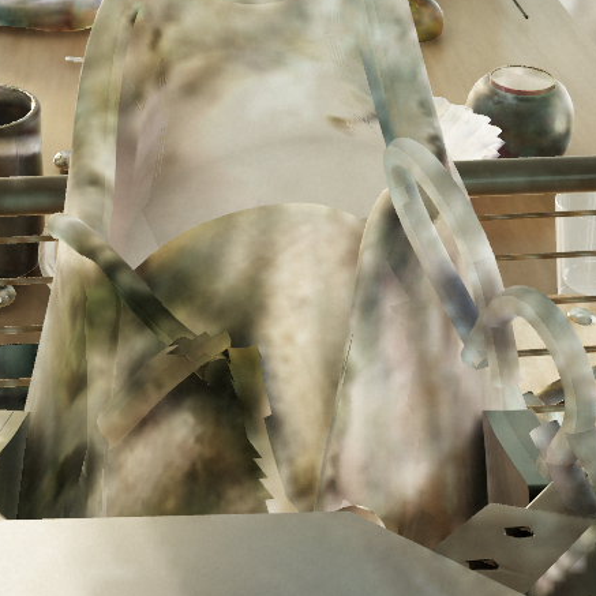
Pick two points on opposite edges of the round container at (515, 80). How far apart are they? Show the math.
True size ≈ 4.1 cm
Endpoints: (489, 80), (554, 80)
Size in the image = 554 - 489 = 65 px
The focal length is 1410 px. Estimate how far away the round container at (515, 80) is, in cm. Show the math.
Depth = focal length · true size / size in the image = 1410 · 4.1 / 65 = 88.9 cm
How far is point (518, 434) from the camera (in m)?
0.181
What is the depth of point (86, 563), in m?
0.063
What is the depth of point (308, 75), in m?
0.275
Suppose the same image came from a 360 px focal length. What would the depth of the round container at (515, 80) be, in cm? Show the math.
Depth = focal length · true size / size in the image = 360 · 4.1 / 65 = 22.7 cm
